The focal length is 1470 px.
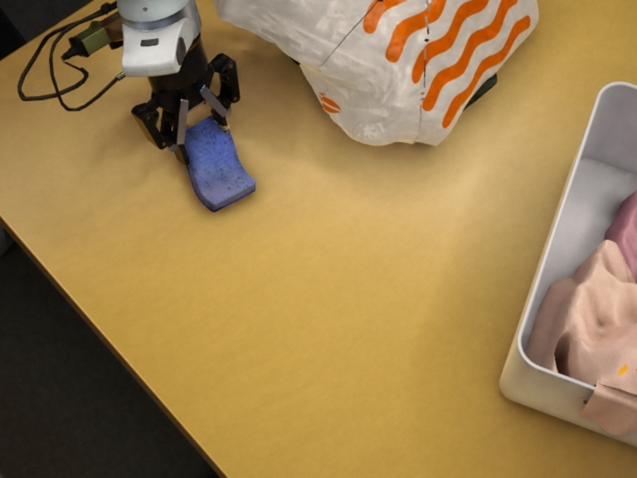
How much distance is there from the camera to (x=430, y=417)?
173.0 centimetres

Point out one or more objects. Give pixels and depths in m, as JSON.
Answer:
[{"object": "blue sponge", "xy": [219, 181], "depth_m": 1.816}]

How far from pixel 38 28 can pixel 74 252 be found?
0.44 m

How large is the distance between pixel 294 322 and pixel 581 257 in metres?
0.37

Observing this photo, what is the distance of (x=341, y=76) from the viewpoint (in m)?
1.79

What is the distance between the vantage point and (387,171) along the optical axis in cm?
186.6

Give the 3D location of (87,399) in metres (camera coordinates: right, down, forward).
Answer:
(-0.305, 0.212, 1.953)

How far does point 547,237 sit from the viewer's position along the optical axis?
184.3cm

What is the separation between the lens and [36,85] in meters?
1.88

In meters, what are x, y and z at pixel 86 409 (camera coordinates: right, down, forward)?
(-0.305, 0.225, 1.948)

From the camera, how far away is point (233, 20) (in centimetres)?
179.5

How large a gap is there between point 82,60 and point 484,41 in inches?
20.30

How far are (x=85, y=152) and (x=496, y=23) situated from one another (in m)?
0.54

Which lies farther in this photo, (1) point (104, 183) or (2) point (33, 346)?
(2) point (33, 346)

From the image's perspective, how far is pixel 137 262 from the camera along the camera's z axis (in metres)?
1.79

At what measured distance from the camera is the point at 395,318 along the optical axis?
1.78 m

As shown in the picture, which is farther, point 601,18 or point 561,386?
point 601,18
